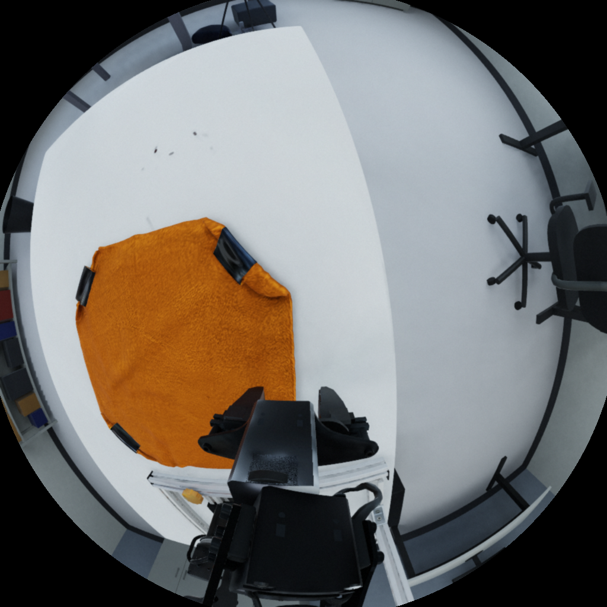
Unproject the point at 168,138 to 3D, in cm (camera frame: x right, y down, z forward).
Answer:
(-15.0, -18.3, 16.0)

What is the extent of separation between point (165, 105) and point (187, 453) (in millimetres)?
439

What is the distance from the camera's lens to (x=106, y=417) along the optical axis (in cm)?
19.6

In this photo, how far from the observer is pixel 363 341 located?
7.51 inches

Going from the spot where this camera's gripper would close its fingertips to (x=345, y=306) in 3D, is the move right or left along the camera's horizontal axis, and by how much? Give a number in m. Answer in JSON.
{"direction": "right", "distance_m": 0.046}

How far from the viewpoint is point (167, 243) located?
0.569 ft

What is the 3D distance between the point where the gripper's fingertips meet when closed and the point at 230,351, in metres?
0.068

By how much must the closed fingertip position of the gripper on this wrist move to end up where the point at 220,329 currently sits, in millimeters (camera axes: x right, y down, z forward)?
(-64, -50, 21)

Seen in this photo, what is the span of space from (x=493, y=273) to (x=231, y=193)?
55.03 inches

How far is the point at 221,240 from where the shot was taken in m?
0.171

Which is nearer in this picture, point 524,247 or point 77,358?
point 77,358

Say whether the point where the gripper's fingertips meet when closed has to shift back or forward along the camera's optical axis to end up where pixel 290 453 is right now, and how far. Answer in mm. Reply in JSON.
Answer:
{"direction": "back", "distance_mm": 100}

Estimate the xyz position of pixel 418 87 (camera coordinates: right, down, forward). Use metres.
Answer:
(0.745, -1.404, 0.772)

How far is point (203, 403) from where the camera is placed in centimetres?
19.2

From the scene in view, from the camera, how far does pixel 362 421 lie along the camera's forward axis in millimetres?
122

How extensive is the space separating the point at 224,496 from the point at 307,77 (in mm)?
522

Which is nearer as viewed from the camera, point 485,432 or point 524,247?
point 524,247

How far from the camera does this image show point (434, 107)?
0.794m

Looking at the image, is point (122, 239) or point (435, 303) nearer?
point (122, 239)

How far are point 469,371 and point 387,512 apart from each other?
113.6 centimetres

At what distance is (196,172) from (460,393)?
1.517 meters

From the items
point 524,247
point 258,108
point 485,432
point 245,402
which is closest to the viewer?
point 245,402

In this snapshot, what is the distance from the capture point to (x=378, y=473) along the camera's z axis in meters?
0.191

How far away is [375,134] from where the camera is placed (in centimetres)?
82.8

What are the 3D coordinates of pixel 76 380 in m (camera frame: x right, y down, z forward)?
(-0.353, 0.120, 0.191)

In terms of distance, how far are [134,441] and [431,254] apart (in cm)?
119.3

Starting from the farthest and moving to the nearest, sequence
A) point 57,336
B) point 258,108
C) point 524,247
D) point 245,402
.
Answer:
point 524,247 → point 57,336 → point 258,108 → point 245,402
